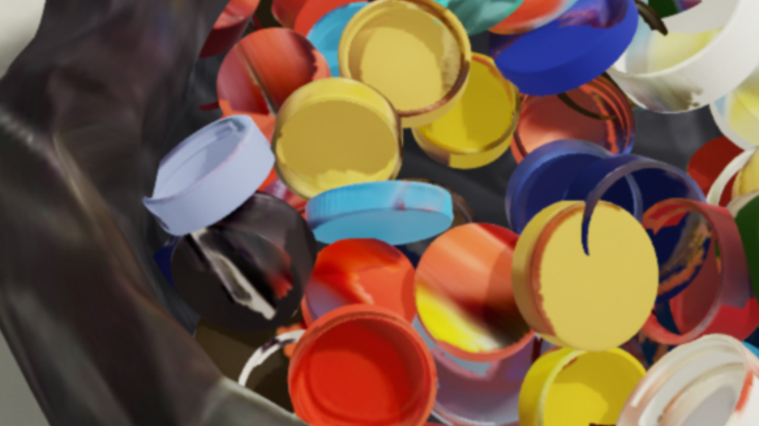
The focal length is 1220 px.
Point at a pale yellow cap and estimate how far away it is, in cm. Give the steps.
Location: (597, 304)
Edges: (511, 276), (658, 276)
Apparent size = 658 - 511 = 147 px
True size ≈ 2.9 cm
Depth = focal length × true size / apparent size = 1220 × 2.9 / 147 = 24.1 cm
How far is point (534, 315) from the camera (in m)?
0.227
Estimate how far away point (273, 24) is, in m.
0.291
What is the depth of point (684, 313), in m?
0.245
